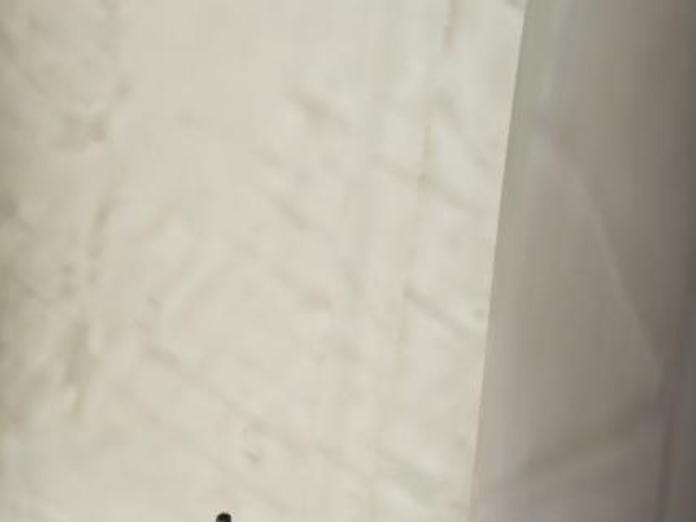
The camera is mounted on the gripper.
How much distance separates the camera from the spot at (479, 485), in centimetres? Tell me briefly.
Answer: 19.9 centimetres.
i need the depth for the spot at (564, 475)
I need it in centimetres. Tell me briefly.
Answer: Around 13.2 centimetres.
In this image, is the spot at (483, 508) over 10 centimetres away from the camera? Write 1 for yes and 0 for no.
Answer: 1
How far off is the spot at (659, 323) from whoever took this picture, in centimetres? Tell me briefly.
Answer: Roughly 10.0 centimetres.
